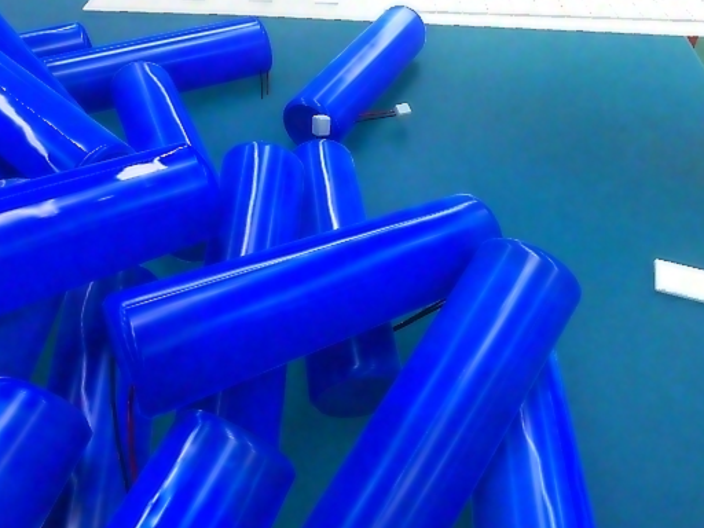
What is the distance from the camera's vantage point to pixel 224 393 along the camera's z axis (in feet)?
0.283

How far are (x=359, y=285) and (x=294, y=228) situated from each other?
1.22 inches

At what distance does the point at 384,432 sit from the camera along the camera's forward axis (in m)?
0.076

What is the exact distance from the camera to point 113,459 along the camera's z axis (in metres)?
0.083

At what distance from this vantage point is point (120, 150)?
0.109 meters

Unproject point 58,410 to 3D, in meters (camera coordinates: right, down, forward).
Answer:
(-0.038, 0.019, 0.070)

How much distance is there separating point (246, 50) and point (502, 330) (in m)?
0.133

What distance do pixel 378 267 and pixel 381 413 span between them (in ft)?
0.073

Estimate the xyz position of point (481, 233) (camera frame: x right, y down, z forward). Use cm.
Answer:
(2.3, -0.5, 9.6)

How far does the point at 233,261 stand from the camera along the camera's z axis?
8.0 centimetres

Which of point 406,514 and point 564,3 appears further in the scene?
point 564,3

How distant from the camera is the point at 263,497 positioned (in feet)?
0.214

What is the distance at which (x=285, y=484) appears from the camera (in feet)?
0.226

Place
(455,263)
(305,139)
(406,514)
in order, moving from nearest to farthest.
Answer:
1. (406,514)
2. (455,263)
3. (305,139)

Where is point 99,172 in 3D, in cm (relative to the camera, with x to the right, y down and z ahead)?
(-3.9, -1.4, 8.5)

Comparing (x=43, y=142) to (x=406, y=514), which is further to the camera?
(x=43, y=142)

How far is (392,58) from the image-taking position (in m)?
0.168

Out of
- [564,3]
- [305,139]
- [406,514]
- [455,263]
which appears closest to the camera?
[406,514]

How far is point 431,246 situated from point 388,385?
0.088 feet

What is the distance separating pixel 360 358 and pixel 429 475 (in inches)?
1.04

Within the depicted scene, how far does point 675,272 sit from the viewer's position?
0.130 meters

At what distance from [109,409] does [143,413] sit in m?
0.021

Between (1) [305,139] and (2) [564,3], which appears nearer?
(1) [305,139]
